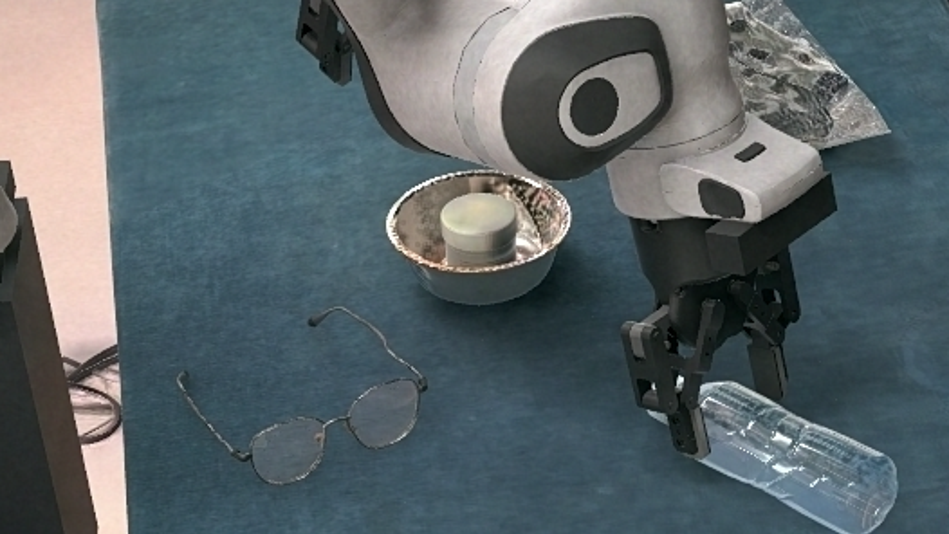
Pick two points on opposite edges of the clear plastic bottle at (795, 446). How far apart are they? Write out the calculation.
Real span ~ 5.3 cm
Endpoints: (772, 494), (809, 420)
Span in the image = sqrt((809 - 772)**2 + (494 - 420)**2) = 83 px
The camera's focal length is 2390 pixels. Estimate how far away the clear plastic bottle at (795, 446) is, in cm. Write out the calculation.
Depth = focal length * real span / span in the image = 2390 * 5.3 / 83 = 152.6 cm
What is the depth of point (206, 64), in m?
1.974
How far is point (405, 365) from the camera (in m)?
1.595
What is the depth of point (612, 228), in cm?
177.1
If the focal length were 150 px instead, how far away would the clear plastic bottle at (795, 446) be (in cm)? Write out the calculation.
Depth = focal length * real span / span in the image = 150 * 5.3 / 83 = 9.6 cm
